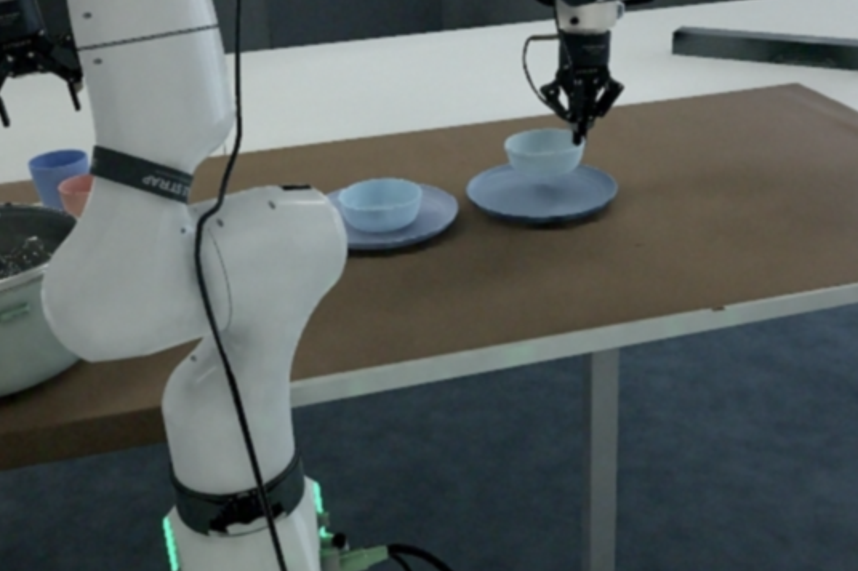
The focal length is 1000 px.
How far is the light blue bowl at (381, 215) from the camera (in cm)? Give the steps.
Actual span ~ 11.1 cm
Edges: (340, 205), (419, 205)
Apparent span = 419 - 340 = 79 px
Depth = focal length * actual span / apparent span = 1000 * 11.1 / 79 = 140.5 cm
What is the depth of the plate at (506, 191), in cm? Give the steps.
Actual span ~ 22.4 cm
Edges: (467, 192), (615, 192)
Apparent span = 615 - 467 = 148 px
Depth = focal length * actual span / apparent span = 1000 * 22.4 / 148 = 151.4 cm
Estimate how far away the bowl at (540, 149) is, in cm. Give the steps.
Actual span ~ 11.1 cm
Edges: (507, 153), (582, 153)
Apparent span = 582 - 507 = 75 px
Depth = focal length * actual span / apparent span = 1000 * 11.1 / 75 = 148.0 cm
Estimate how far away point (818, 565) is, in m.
1.82
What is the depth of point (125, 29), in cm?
73.7
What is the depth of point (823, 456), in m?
2.11
